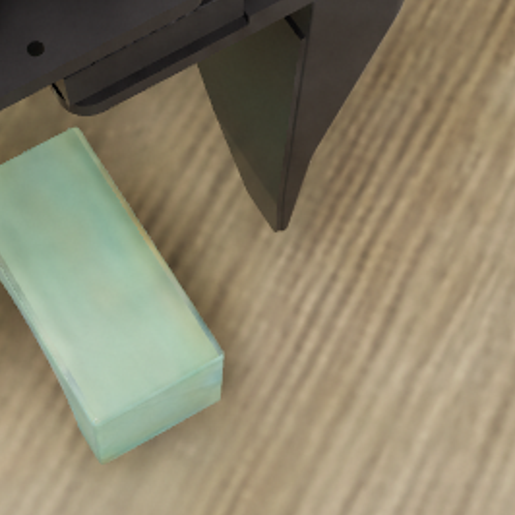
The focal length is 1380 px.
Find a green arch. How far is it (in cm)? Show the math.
Position in the image: (24, 219)
Endpoints: (15, 157), (172, 426)
Size in pixels = sqrt((172 - 15)^2 + (426 - 157)^2) = 311 px
True size ≈ 6.5 cm
Depth = focal length * true size / size in pixels = 1380 * 6.5 / 311 = 28.8 cm
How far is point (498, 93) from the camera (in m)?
0.321
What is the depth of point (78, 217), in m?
0.284
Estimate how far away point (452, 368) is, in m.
0.295
